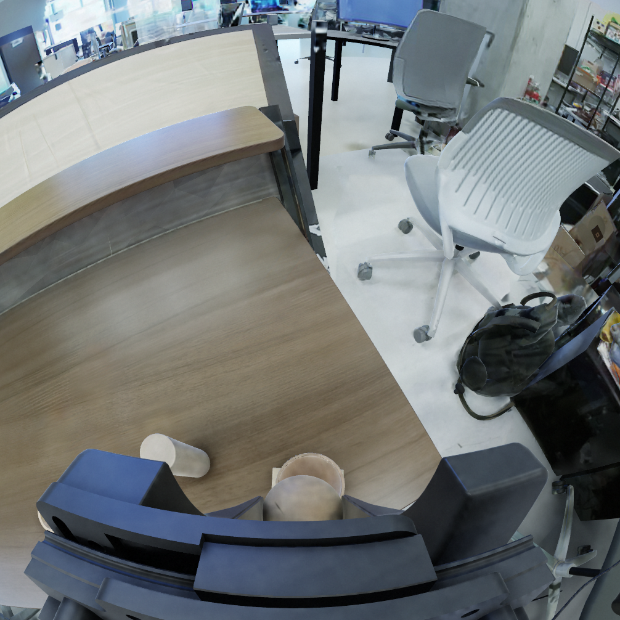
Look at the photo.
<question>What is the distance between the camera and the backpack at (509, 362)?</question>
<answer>910 millimeters.</answer>
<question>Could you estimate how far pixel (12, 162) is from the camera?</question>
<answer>278 millimeters.</answer>
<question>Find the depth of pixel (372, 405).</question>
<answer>296 millimeters.</answer>
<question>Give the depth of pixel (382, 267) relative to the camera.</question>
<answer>1311 millimeters.</answer>
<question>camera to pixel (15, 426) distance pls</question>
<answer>246 millimeters.</answer>
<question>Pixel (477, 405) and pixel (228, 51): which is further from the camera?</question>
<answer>Pixel (477, 405).</answer>
